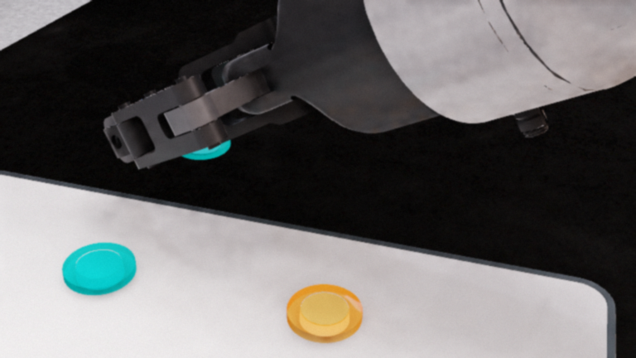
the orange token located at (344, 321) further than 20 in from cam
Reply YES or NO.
NO

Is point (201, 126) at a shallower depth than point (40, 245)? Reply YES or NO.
YES

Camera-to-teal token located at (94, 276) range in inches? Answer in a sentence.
In this image, the depth of the teal token located at (94, 276) is roughly 13.7 in.

